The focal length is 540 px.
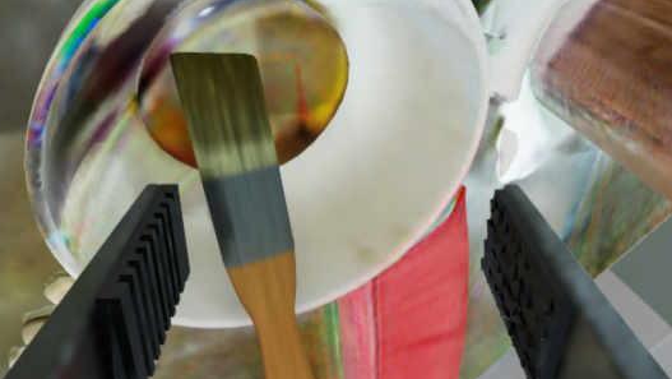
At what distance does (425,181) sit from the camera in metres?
0.23

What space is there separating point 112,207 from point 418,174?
0.397 ft

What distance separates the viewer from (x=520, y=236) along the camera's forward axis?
0.11 m

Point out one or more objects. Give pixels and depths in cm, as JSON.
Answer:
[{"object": "pastry brush", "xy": [245, 158], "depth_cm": 20.2}]

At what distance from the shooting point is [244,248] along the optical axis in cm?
20.3

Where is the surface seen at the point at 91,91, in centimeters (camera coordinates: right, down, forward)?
(-8.4, -3.4, 18.4)

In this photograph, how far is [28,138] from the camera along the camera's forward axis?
0.14 meters

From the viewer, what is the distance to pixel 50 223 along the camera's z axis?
0.15 meters

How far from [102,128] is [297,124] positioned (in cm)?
7.8

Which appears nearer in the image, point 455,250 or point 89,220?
point 89,220

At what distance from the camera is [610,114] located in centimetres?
25.2

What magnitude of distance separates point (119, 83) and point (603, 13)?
0.22 m

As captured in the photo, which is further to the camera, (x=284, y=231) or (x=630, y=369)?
(x=284, y=231)

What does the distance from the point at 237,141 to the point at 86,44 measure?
0.06 metres

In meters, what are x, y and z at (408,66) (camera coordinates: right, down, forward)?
(0.029, -0.049, 0.218)

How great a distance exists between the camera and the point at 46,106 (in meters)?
0.13

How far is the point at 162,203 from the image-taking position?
11.3cm

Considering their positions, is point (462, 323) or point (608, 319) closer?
point (608, 319)
